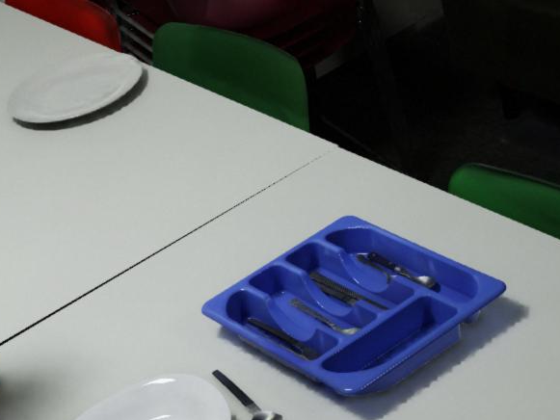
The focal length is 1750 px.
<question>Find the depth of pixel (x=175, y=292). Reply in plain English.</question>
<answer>2.58m from the camera.</answer>
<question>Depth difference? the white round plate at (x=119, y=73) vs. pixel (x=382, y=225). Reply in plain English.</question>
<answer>Something like 0.67m.</answer>
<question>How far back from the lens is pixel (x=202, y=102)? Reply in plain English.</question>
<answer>Estimated at 3.11m.</answer>
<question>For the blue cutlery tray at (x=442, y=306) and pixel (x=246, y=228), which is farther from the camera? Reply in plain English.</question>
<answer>Farther: pixel (x=246, y=228)</answer>
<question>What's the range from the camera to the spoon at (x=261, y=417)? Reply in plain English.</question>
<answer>2.26m.</answer>
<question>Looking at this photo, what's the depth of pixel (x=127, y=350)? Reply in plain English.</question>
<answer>The depth is 2.48m.</answer>
